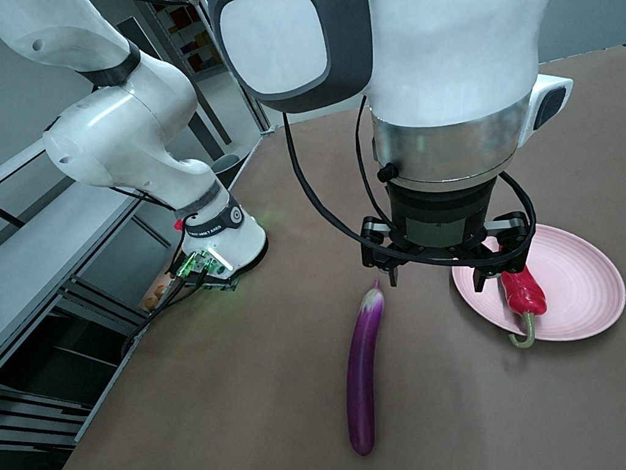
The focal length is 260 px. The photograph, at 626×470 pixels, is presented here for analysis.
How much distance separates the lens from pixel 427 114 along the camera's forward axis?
0.13 metres

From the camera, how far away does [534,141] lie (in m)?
0.59

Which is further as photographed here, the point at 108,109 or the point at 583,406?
the point at 108,109

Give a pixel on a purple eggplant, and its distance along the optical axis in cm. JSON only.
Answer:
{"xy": [357, 373], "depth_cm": 36.9}

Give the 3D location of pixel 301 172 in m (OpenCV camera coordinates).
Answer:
(-0.009, -0.049, 0.204)

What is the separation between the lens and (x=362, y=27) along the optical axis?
0.12 metres

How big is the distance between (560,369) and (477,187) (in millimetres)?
329

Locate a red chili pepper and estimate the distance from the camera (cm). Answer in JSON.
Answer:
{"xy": [522, 295], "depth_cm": 35.4}

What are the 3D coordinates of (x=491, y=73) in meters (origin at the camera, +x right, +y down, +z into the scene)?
(0.080, -0.073, 0.118)

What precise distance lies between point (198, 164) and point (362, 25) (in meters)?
0.44

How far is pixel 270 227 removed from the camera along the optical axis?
70.4cm

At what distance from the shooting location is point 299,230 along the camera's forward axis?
2.161 ft

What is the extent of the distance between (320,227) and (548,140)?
0.54 m

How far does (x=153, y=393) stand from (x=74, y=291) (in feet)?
2.55

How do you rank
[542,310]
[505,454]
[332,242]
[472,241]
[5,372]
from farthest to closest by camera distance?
1. [5,372]
2. [332,242]
3. [542,310]
4. [505,454]
5. [472,241]

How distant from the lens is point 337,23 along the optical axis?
4.53 inches

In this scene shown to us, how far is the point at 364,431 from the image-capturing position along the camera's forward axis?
1.086 feet

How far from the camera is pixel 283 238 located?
65.9 centimetres

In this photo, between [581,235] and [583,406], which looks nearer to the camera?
[583,406]
